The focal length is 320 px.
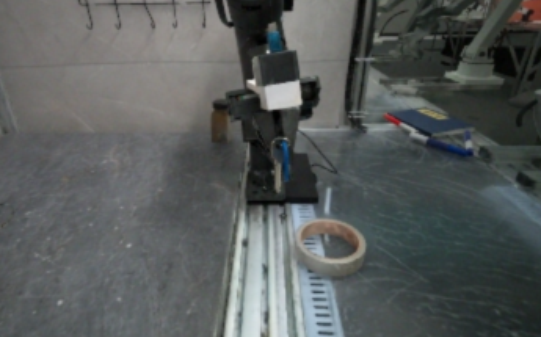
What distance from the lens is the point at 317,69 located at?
0.868m

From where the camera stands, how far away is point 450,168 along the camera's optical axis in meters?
0.694

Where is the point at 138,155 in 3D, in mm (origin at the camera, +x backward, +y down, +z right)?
(-737, -32, -319)

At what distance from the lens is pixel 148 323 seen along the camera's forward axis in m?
0.356

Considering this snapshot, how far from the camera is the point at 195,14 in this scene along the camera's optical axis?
78.9 centimetres

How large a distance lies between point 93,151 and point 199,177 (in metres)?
0.322

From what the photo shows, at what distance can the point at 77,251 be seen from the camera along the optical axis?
45.0cm

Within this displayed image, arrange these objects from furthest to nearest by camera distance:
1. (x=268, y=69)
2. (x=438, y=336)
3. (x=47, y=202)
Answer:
(x=47, y=202)
(x=438, y=336)
(x=268, y=69)

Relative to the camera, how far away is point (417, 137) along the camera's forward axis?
2.655 ft

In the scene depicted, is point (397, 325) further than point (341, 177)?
No

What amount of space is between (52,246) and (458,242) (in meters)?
0.599

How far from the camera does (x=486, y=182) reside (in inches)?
25.38

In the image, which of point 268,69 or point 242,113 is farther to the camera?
point 242,113

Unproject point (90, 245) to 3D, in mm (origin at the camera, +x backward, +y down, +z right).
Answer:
(-463, 115, -275)

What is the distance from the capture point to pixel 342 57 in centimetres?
85.5

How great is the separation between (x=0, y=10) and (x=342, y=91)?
93.7 cm

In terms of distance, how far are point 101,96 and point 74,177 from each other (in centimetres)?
34.2
